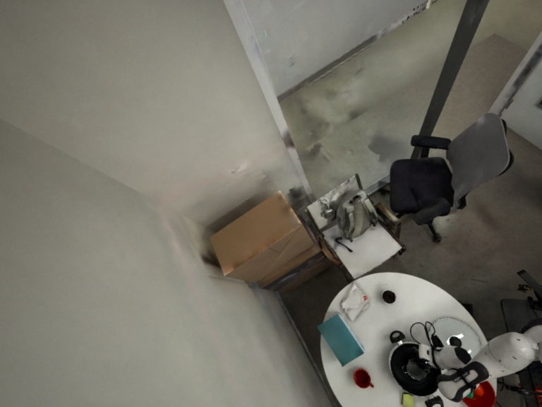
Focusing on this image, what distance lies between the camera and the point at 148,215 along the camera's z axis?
3.942 feet

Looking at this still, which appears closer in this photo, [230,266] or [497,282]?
[230,266]

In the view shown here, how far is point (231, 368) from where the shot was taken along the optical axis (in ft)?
3.54

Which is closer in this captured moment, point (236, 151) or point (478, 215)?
point (236, 151)

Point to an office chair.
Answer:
(411,185)

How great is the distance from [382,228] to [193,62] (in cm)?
165.6

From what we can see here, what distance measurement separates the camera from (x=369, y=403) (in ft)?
4.68

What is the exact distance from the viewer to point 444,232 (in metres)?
2.28

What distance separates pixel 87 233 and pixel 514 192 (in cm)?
309.2

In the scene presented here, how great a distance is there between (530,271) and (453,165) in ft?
3.53

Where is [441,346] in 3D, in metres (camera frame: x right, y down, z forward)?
(0.861, 0.722, 1.276)

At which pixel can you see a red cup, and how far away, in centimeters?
(365, 377), 147.2 centimeters

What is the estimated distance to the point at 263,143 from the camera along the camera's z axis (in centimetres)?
135.7

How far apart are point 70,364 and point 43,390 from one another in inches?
2.61

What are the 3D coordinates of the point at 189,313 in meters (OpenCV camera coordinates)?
(-0.335, 0.451, 1.039)

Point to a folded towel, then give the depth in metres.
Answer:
(353, 312), 1.586 metres

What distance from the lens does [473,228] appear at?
222.7 centimetres

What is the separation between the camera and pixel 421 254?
227.4cm

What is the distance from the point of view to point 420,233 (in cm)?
233.9

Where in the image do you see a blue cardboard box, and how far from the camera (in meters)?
[349, 345], 1.392 meters

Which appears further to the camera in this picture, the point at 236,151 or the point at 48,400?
the point at 236,151

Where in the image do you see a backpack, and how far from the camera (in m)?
[354, 205], 1.655 m
